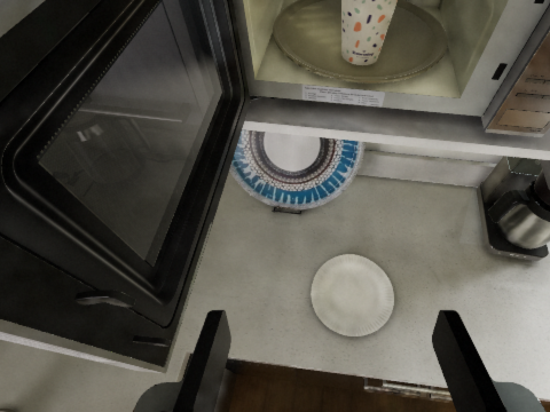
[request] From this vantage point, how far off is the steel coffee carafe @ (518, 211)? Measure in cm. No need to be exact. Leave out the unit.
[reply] 85
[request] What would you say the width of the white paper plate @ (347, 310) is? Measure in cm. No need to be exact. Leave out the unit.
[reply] 22
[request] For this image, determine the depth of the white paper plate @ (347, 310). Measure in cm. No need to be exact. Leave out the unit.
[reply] 83
